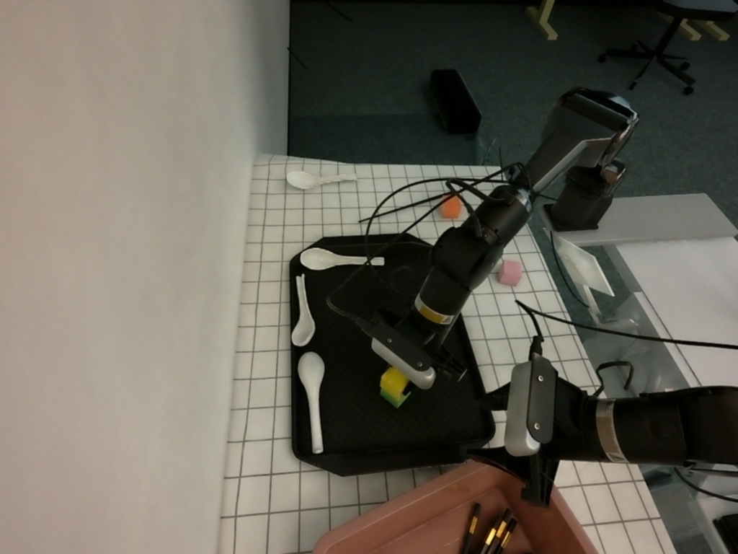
Could you estimate how far pixel (249, 193) is from the camera (centimeters)? 90.0
Report the point-to-point distance between the pink cube at (514, 275) and the white spoon at (313, 361). Use centimeters. 40.1
Quick check: how far is pixel (74, 550) from pixel (629, 447) (centimeters)? 40.5
Do you think the pink cube at (514, 275) or the white spoon at (313, 361) is closer to the camera? white spoon
Guess how far pixel (629, 447) is from the lens. Use centimeters. 35.2
Which one is closer up, pixel (178, 178) or pixel (202, 113)? pixel (178, 178)
Pixel (673, 445) is how far from the camera (centimeters)? 32.9
nearer the camera? pixel (340, 456) or pixel (74, 550) pixel (74, 550)
